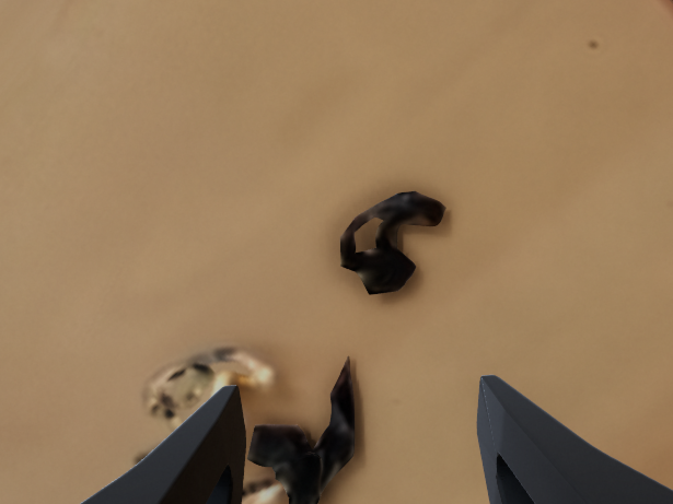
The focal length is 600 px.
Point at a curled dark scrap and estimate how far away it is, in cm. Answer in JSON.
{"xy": [376, 276], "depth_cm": 19.6}
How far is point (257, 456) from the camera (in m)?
0.208
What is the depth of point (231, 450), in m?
0.104
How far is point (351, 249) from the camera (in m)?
0.195
